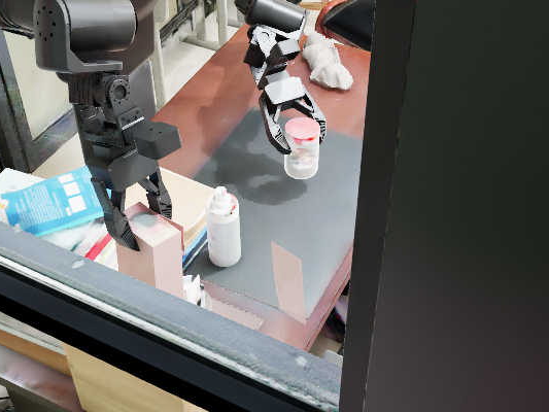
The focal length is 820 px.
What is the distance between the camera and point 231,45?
83.59 inches

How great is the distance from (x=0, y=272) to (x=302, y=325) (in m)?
0.600

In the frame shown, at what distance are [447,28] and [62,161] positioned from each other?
263.0 centimetres

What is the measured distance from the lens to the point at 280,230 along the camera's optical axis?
1.642 m

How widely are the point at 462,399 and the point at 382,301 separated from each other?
114mm

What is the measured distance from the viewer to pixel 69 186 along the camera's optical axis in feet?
4.383

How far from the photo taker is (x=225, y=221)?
4.875 feet

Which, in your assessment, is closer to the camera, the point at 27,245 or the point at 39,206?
the point at 27,245

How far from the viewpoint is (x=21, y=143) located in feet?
9.238

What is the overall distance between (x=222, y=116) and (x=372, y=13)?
3.592 ft

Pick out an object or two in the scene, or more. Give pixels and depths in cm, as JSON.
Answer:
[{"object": "translucent pink sheet", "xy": [285, 293], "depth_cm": 143.7}, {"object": "red lidded jar", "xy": [301, 157], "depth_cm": 163.9}]

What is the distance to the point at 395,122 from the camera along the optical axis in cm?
54.1

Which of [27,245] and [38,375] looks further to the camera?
[38,375]

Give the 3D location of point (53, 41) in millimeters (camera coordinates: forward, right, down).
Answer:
(1044, -282, -209)

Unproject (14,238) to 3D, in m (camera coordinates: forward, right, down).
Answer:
(1.083, -0.343, 0.043)

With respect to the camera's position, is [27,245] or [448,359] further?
[27,245]

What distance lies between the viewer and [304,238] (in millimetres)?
1625

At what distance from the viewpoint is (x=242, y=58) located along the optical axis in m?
2.082
